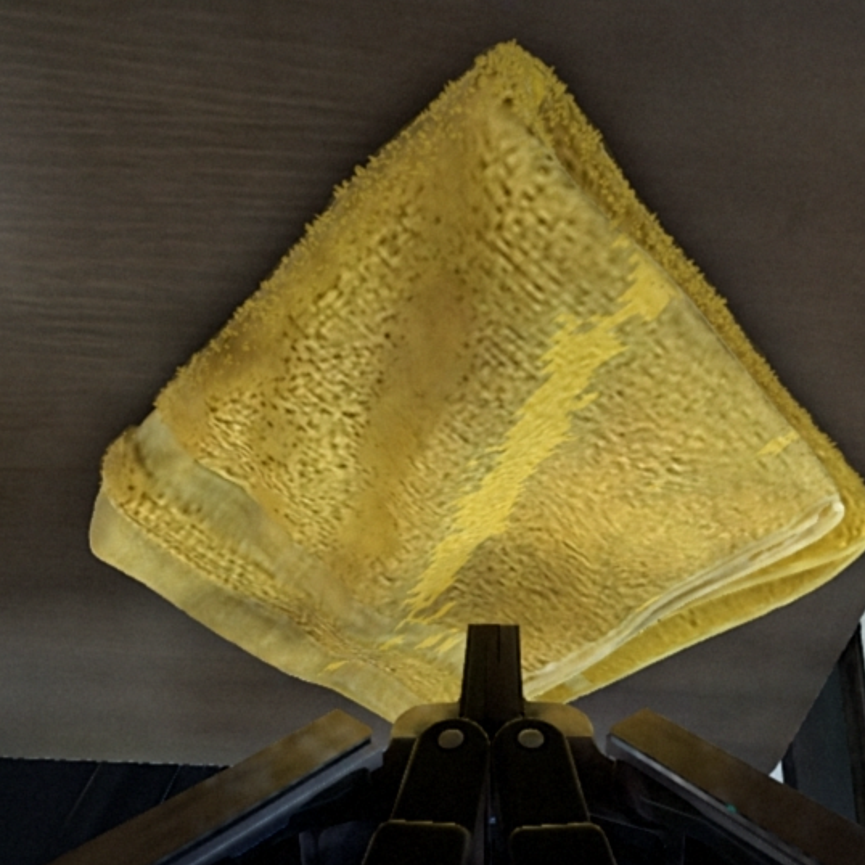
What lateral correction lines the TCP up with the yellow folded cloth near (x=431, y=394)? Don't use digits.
Left by fourteen millimetres
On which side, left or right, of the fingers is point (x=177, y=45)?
Left
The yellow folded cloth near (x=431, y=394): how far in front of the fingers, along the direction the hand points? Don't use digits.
Nine millimetres
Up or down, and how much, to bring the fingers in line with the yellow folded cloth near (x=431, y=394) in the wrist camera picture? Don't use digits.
Up by sixty-one millimetres
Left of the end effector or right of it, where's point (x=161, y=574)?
Left
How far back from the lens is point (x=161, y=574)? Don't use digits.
One hundred eighty-nine millimetres
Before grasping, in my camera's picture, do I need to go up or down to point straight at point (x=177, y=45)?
Up
